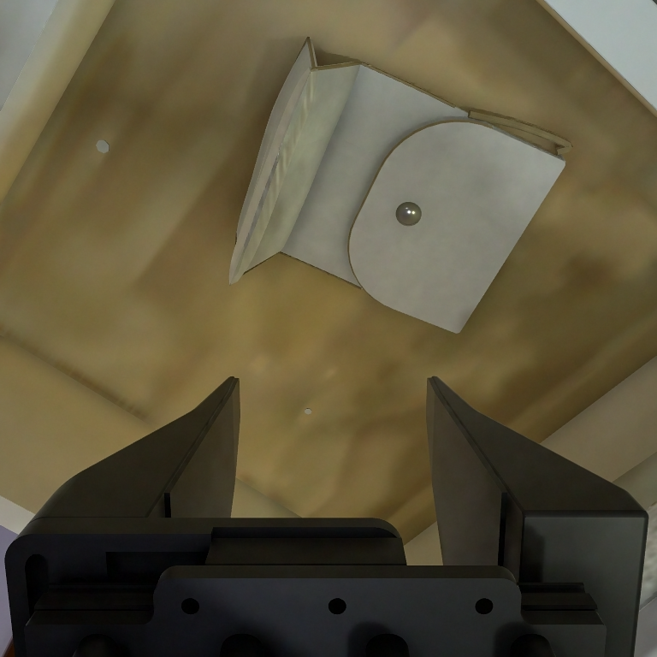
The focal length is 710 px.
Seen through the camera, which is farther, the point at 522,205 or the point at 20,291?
the point at 20,291

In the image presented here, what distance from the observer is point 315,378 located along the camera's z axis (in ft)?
1.207

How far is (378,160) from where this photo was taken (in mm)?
297

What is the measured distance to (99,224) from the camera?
33.0cm

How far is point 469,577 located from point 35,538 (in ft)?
0.211

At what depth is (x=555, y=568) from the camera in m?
0.116

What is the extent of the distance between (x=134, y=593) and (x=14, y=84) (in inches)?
7.33

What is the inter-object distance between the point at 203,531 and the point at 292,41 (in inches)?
8.87

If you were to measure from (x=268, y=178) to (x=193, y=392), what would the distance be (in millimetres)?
153

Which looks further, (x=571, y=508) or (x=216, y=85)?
(x=216, y=85)

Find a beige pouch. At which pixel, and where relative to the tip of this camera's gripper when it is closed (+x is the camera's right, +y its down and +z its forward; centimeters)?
[314,196], offset (-0.7, -7.6, 11.9)

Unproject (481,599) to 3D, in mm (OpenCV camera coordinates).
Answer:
(22, 38, 100)

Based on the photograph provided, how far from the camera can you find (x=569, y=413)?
36.7cm

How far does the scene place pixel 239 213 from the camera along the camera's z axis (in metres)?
0.322

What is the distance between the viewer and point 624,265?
32.1 cm

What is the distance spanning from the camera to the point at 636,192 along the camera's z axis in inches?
11.92

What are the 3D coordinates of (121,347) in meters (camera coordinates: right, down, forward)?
(-0.107, 0.010, 0.367)

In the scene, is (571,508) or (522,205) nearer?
(571,508)
